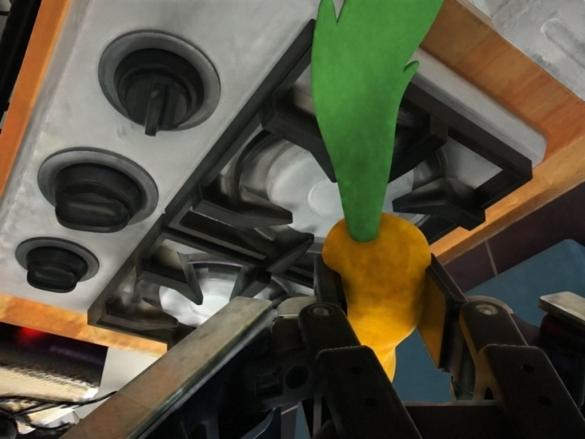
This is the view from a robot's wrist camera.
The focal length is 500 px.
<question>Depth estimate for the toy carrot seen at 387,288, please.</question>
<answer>Its depth is about 146 mm.</answer>
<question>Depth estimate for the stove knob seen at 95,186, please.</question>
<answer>Its depth is about 244 mm.</answer>
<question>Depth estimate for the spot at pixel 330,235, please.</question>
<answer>Its depth is about 157 mm.</answer>
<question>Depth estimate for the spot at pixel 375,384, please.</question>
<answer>Its depth is about 91 mm.</answer>
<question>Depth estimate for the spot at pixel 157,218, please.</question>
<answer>Its depth is about 284 mm.</answer>
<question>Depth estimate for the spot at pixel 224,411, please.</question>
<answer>Its depth is about 120 mm.</answer>
